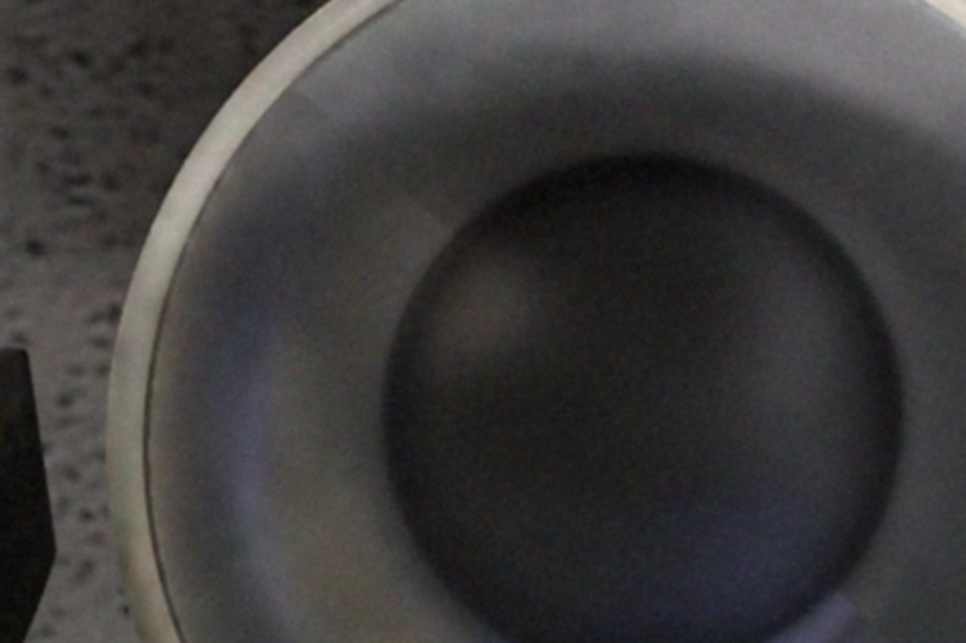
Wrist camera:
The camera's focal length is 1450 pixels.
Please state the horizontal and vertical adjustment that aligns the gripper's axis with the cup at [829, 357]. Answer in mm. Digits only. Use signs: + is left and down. -24, 34
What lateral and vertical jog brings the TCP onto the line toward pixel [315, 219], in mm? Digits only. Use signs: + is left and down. 31, -12
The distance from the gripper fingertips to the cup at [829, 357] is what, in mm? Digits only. 84
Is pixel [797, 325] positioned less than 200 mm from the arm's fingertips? Yes
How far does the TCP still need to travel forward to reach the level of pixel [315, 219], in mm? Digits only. 23
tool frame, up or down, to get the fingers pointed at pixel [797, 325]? down
